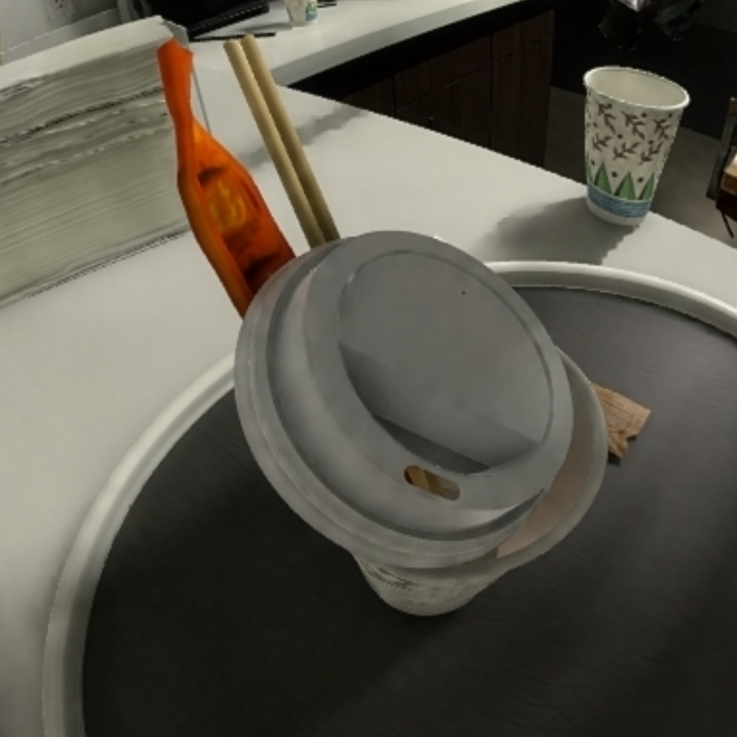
The range from the camera to the paper cup at pixel [614, 127] is 33.3 centimetres.
The range from the camera to the cup lid at pixel [339, 437] is 9.7 centimetres.
The range from the camera to the orange packet at pixel [233, 253] is 12.5 centimetres.
